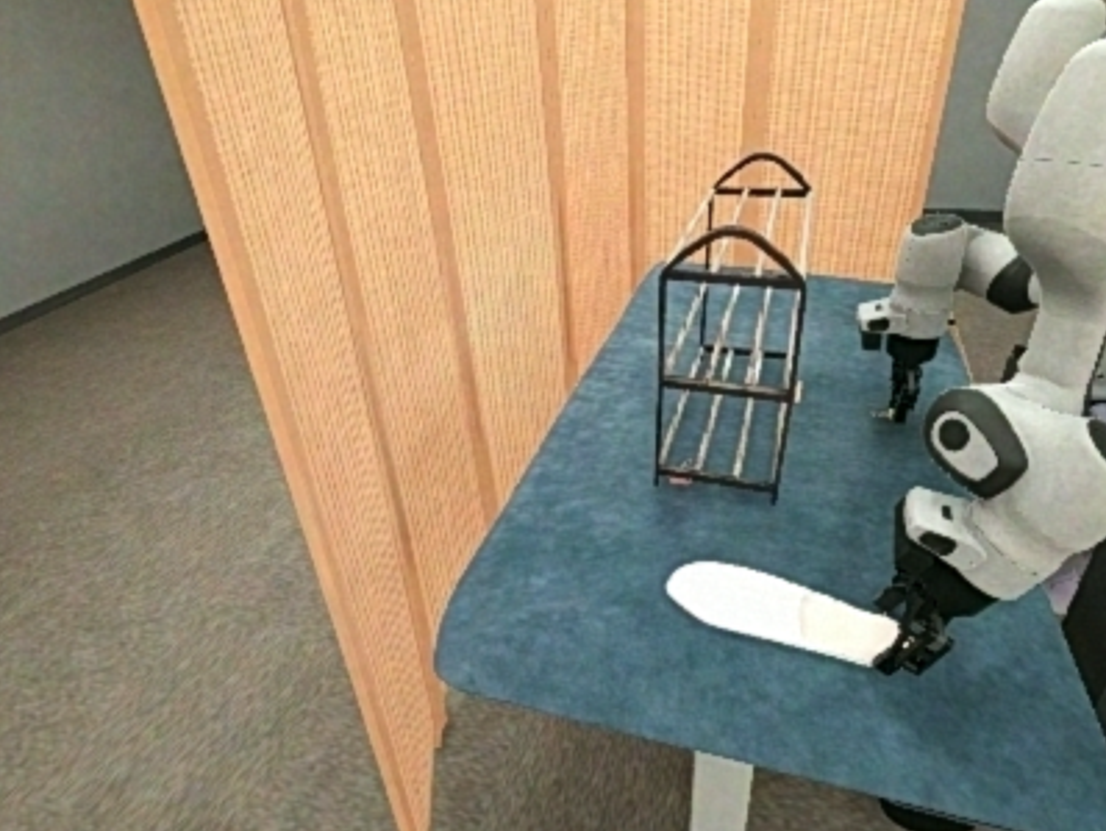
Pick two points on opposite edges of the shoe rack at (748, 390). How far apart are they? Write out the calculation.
Real size ≈ 18.8 cm
Edges: (658, 321), (802, 331)
Size in pixels = √((802 - 658)² + (331 - 321)²) = 144 px
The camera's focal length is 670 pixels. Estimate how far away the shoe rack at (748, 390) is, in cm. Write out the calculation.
Depth = focal length · real size / size in pixels = 670 · 18.8 / 144 = 87.5 cm
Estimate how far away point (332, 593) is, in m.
0.86
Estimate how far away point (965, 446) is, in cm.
64.1
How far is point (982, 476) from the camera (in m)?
0.63
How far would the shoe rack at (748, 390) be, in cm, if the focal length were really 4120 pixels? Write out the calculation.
Depth = focal length · real size / size in pixels = 4120 · 18.8 / 144 = 537.9 cm
